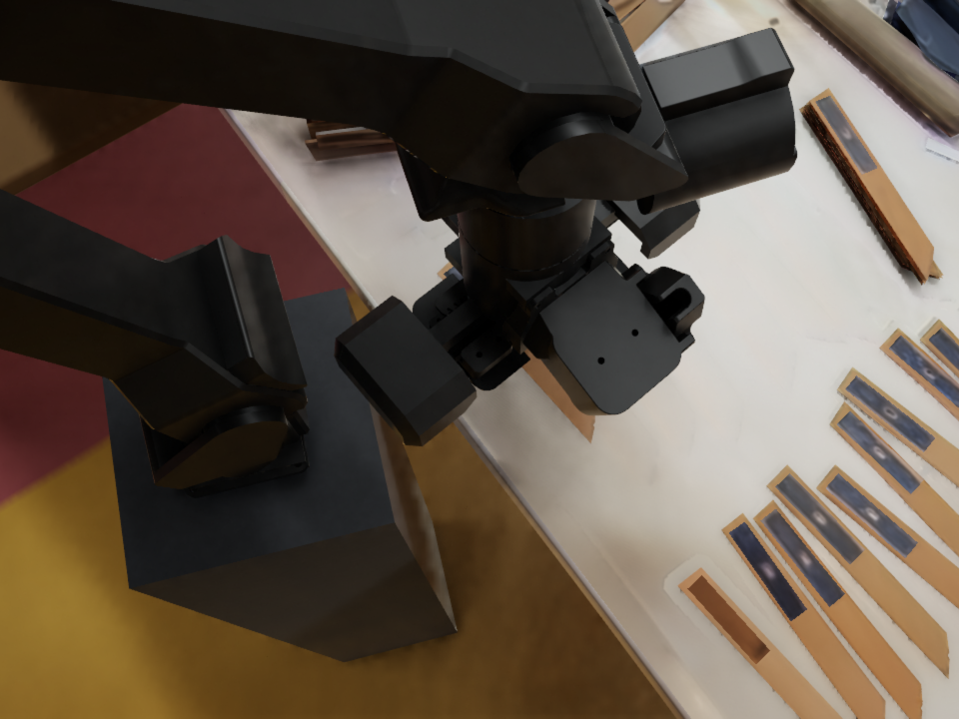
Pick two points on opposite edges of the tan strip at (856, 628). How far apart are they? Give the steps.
True size ≈ 12.6 cm
Endpoints: (761, 510), (921, 710)
Size in the image = √((921 − 761)² + (710 − 510)²) = 256 px
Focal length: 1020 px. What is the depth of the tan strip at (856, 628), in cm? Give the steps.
Depth = focal length × true size / size in the image = 1020 × 12.6 / 256 = 50.2 cm
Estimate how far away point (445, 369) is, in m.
0.459
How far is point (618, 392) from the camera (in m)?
0.443
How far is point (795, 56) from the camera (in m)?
0.647
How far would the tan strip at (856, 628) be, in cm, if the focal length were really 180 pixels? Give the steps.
Depth = focal length × true size / size in the image = 180 × 12.6 / 256 = 8.9 cm
